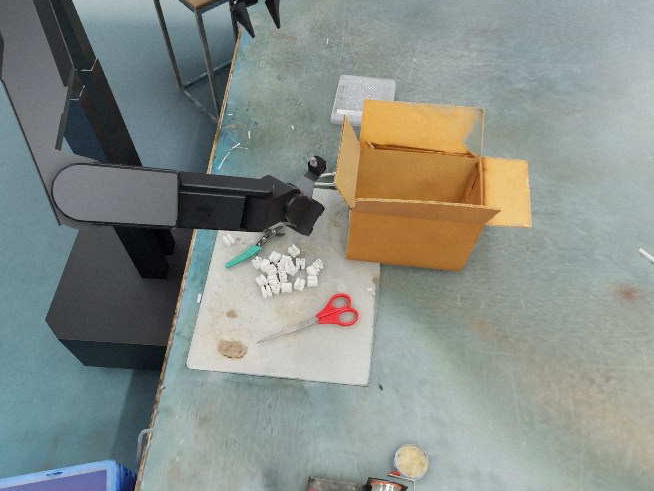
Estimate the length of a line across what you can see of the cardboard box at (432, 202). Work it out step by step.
Actual size ≈ 30.6 cm
Opposite edges: (427, 267), (440, 105)
Size in the image = sqrt((440 - 427)^2 + (267 - 105)^2) = 163 px
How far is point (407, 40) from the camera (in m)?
1.424
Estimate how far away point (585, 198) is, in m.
1.133
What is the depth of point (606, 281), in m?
1.026
